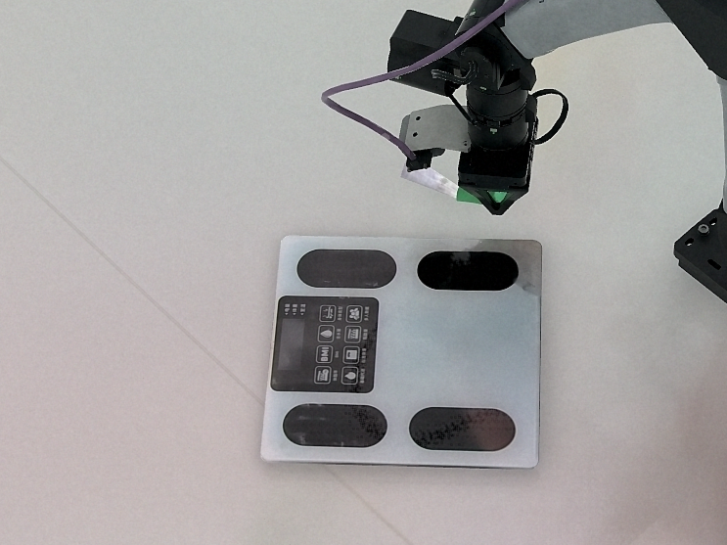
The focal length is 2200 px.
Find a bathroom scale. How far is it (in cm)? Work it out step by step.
Location: (457, 394)
Endpoints: (270, 347), (540, 355)
Size in pixels = √((540 − 270)² + (355 − 347)²) = 270 px
Physical size ≈ 26.1 cm
Depth = focal length × physical size / size in pixels = 2200 × 26.1 / 270 = 212.7 cm
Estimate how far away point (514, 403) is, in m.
2.083
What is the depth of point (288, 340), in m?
2.142
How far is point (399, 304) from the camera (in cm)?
215.6
